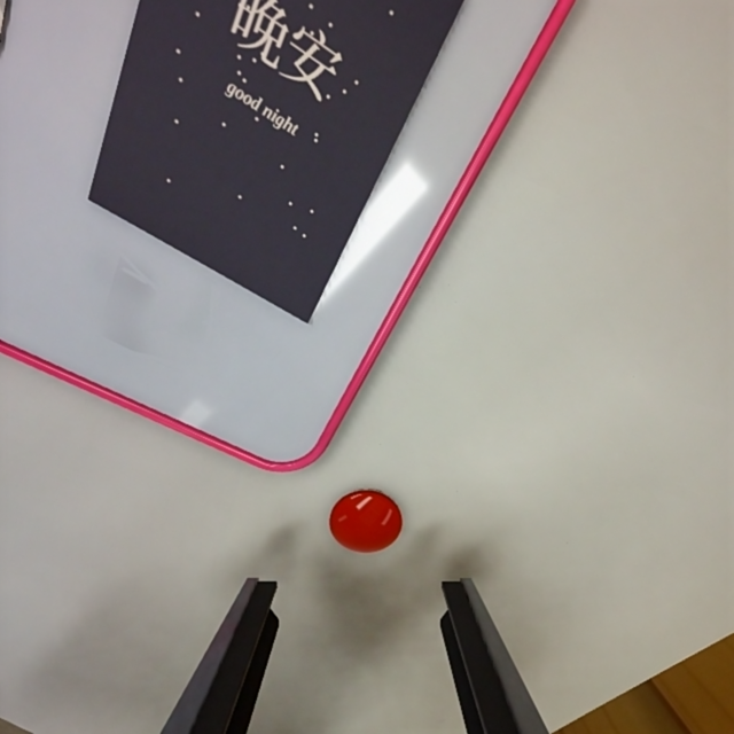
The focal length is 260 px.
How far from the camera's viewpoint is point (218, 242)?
0.102 meters

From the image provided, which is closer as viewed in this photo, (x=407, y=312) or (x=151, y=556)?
(x=407, y=312)

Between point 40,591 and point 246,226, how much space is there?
0.244m

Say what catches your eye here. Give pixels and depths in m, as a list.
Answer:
- pink framed whiteboard (143, 302): 0.109 m
- red magnet (359, 510): 0.133 m

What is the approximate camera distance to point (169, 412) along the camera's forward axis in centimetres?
12.0

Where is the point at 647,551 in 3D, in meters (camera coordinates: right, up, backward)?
(0.161, -0.106, -0.150)

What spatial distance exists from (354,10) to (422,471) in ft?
0.599

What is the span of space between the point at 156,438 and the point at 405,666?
21.2 centimetres

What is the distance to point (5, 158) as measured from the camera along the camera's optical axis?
9.6cm

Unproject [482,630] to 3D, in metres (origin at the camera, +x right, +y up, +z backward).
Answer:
(0.037, -0.086, -0.085)

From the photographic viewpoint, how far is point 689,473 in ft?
0.453

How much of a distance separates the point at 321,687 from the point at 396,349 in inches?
9.26

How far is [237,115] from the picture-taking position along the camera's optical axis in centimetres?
9.2

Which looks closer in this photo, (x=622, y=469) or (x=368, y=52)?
(x=368, y=52)

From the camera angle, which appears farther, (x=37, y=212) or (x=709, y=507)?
(x=709, y=507)

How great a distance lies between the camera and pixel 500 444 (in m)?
0.134

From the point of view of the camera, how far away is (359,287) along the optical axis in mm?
108

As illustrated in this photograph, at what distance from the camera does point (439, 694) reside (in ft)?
0.585
